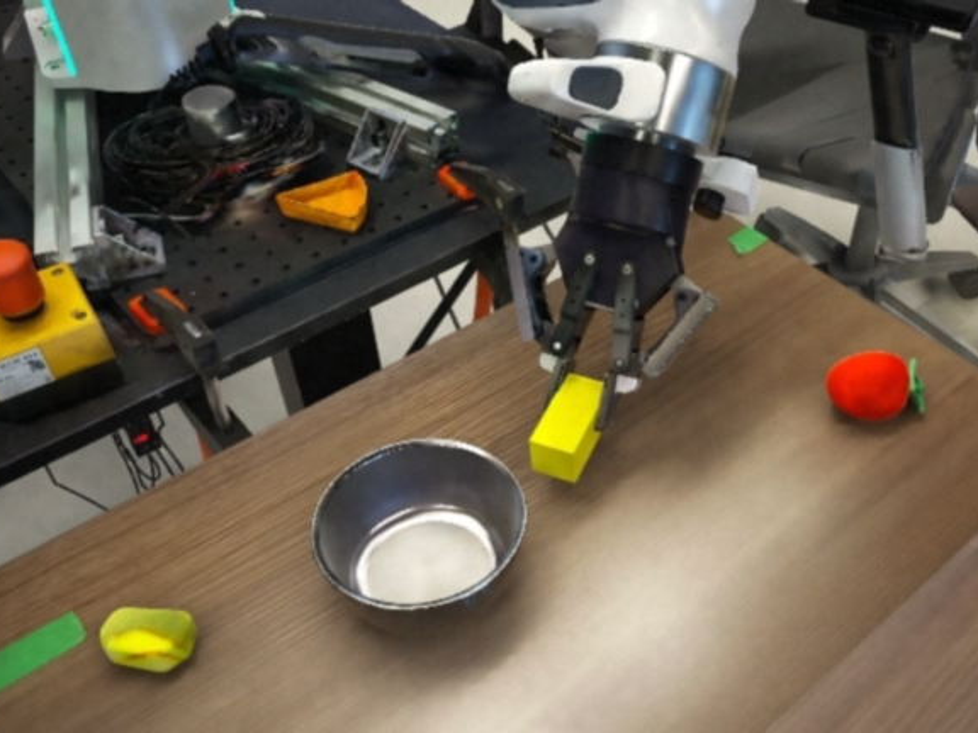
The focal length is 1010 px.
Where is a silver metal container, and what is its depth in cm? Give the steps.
Location: (464, 508)
Endpoints: (349, 604), (496, 458)
Size in pixels = √((496 - 349)² + (604 - 458)²) = 207 px
Real size ≈ 11.9 cm
Depth = focal length · real size / size in pixels = 1010 · 11.9 / 207 = 58.1 cm
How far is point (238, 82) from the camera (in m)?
0.96
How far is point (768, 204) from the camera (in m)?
2.12
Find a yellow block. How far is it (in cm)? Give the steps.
Location: (569, 425)
Endpoints: (546, 473), (593, 380)
Size in pixels = √((593 - 546)² + (473 - 380)²) = 104 px
Real size ≈ 6.6 cm
Depth = focal length · real size / size in pixels = 1010 · 6.6 / 104 = 64.1 cm
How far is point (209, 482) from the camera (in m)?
0.64
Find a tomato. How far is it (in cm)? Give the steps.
Location: (871, 392)
Endpoints: (867, 351), (882, 420)
Size in pixels = √((882 - 867)² + (420 - 351)²) = 71 px
Real size ≈ 4.8 cm
Depth = focal length · real size / size in pixels = 1010 · 4.8 / 71 = 68.3 cm
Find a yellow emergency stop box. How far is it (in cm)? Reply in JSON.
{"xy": [61, 343], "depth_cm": 65.3}
